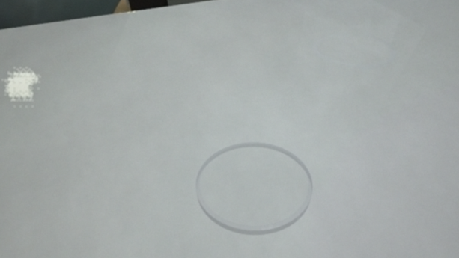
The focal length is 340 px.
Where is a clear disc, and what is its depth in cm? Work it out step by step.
Location: (272, 188)
Endpoints: (196, 188), (312, 188)
Size in the image = 312 - 196 = 116 px
Actual size ~ 2.7 cm
Distance from the camera = focal length * actual size / size in the image = 340 * 2.7 / 116 = 7.9 cm
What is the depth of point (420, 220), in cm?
7.3
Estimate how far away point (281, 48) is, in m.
0.130
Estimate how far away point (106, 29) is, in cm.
15.1
